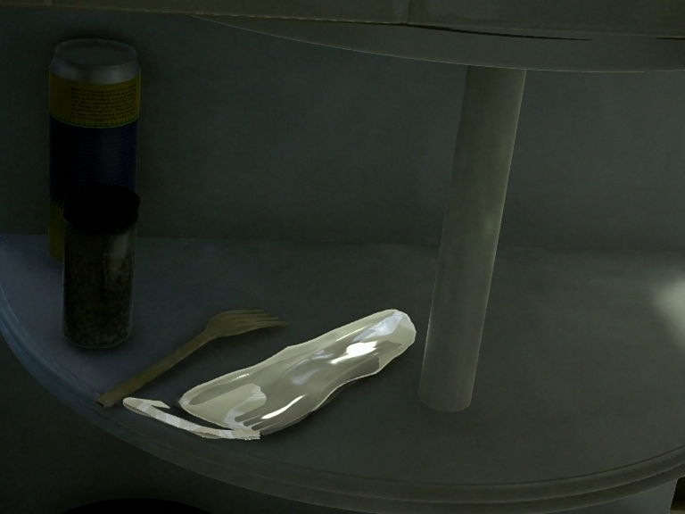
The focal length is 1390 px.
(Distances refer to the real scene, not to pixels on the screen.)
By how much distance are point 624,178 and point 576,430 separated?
0.265 meters

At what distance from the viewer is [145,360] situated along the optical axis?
0.835 meters

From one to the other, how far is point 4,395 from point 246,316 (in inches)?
9.79

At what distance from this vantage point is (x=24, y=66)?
912 millimetres

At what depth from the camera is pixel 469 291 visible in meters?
0.782

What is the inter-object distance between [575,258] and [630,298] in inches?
2.51

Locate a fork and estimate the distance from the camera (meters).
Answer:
[244, 317], 0.870 meters

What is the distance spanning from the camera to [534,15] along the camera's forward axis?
0.623m

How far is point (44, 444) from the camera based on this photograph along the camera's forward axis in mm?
1047

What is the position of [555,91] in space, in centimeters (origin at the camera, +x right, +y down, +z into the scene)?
(14.9, -11.6, 97.5)

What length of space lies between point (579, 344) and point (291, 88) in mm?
258

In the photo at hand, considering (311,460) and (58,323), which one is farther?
(58,323)

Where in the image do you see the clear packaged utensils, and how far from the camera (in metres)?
[280,393], 0.787 metres

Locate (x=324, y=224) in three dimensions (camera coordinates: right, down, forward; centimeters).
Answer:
(-1.3, -2.3, 99.7)

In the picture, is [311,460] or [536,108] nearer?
[311,460]

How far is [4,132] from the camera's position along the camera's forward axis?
0.930 m

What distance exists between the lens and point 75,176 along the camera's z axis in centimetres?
88.6

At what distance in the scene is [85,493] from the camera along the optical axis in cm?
107.3

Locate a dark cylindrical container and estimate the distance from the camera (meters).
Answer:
(91, 274), 0.814 meters
